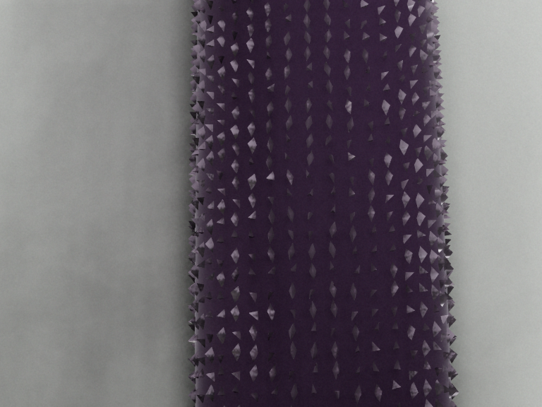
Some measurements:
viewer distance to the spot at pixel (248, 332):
9.3 cm
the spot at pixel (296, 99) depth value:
9.8 cm
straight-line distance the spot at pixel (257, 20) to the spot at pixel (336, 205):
2.9 cm
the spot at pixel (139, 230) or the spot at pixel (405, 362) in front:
The spot at pixel (405, 362)
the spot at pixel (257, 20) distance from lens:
10.3 cm
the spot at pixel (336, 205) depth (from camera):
9.4 cm
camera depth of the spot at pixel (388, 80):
10.1 cm
